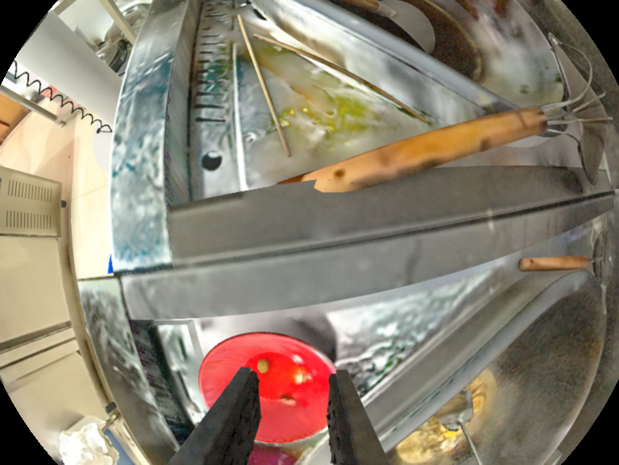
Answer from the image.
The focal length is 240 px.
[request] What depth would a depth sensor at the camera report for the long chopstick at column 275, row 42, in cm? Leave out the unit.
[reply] 23.9
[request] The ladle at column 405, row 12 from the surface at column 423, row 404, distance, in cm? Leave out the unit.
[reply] 66.4
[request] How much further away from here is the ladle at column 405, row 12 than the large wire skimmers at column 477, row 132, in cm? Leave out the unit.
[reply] 14.6
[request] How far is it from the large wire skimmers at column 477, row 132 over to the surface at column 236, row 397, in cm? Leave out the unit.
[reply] 25.8
